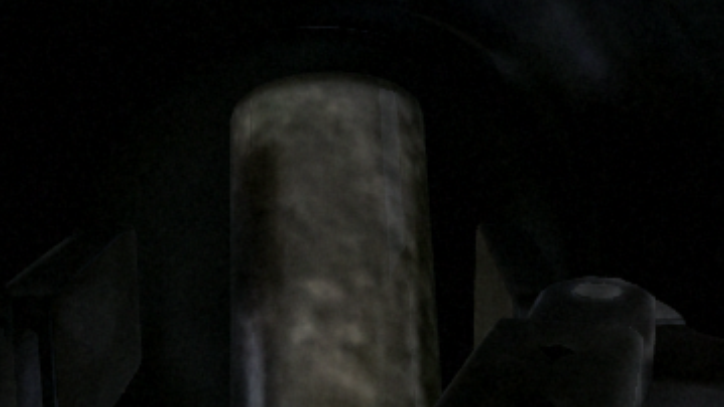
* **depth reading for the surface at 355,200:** 16.3cm
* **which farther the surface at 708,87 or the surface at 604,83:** the surface at 604,83
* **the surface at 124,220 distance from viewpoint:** 20.4cm
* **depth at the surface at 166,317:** 19.9cm
